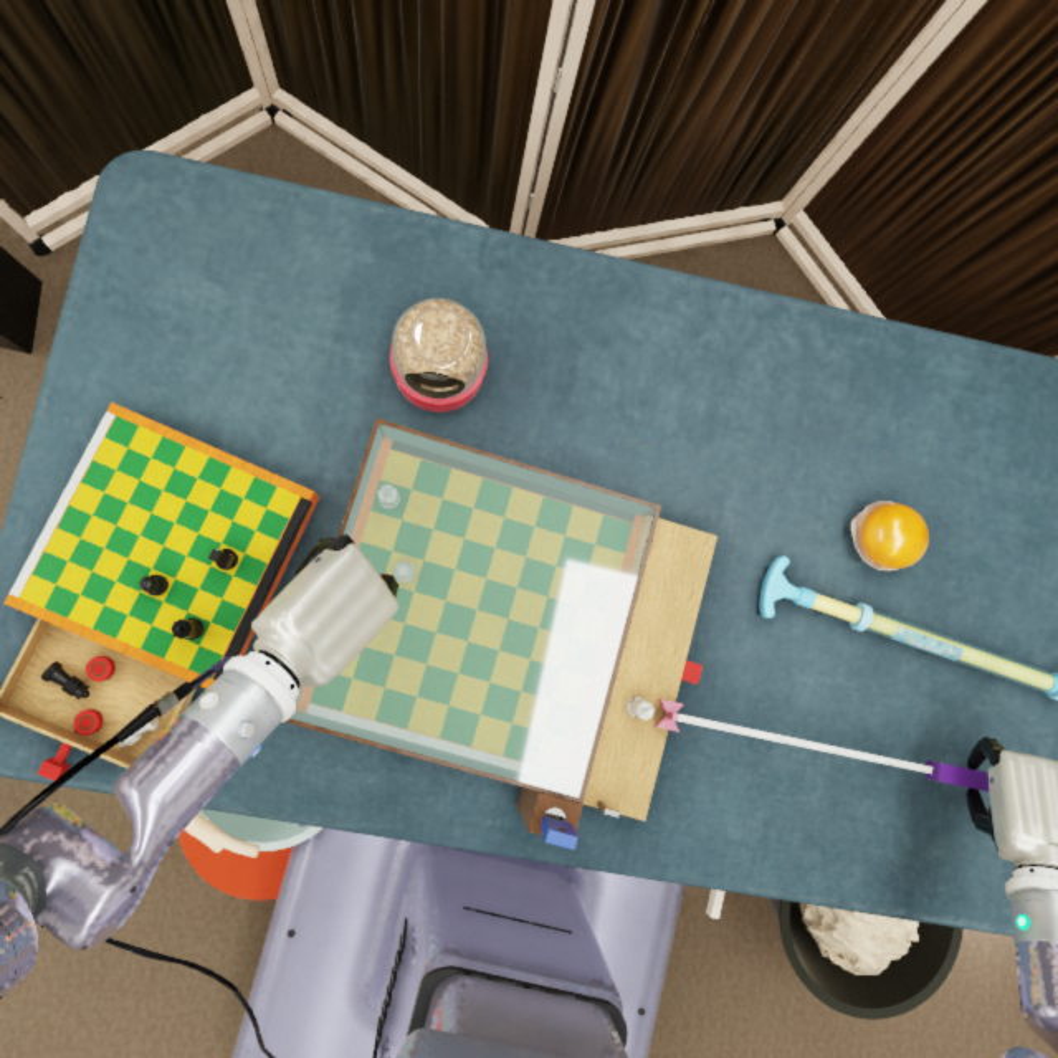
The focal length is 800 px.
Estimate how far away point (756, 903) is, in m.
1.615
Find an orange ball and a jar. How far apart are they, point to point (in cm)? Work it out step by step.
Orange ball: pixel (886, 529), depth ≈ 90.6 cm
Jar: pixel (453, 341), depth ≈ 82.4 cm
Offset in the image plane ≈ 52.0 cm
Depth offset = 90.6 - 82.4 = 8.2 cm
Total distance = √(offset in the image plane² + depth offset²) = √(52.0² + 8.2²) = 52.6 cm
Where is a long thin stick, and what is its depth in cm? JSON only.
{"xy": [974, 776], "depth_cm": 87.4}
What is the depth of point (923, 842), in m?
0.930
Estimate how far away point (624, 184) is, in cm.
144.3
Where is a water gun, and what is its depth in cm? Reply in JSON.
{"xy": [954, 652], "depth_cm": 93.2}
